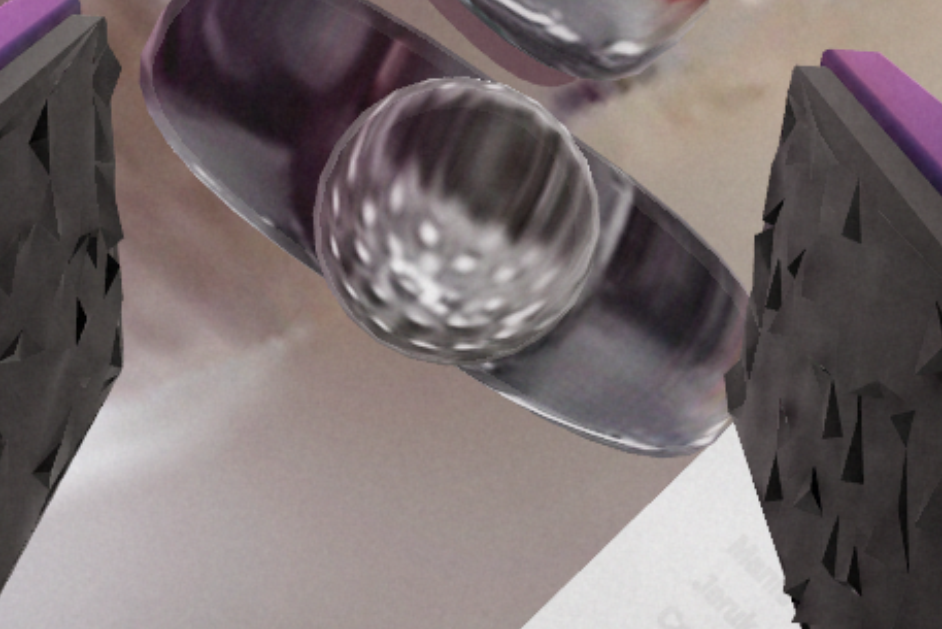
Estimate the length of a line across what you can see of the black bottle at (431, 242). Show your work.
Physical size ≈ 2.5 cm
Edge pixels: (373, 338), (522, 95)
Size in pixels = √((522 − 373)² + (338 − 95)²) = 285 px
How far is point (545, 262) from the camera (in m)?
0.110
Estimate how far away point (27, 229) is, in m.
0.072
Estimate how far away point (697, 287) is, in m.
0.133
